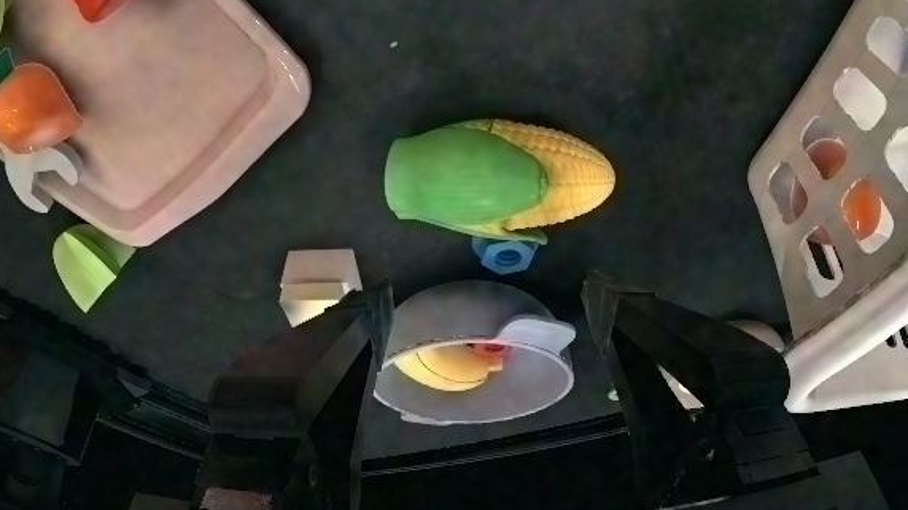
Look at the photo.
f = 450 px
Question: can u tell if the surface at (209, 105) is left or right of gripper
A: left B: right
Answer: A: left

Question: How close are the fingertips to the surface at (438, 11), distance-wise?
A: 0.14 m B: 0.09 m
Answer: B: 0.09 m

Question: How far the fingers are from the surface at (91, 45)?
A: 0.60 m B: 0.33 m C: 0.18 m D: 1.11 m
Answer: C: 0.18 m

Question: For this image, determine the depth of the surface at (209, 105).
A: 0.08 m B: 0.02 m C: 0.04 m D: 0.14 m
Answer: D: 0.14 m

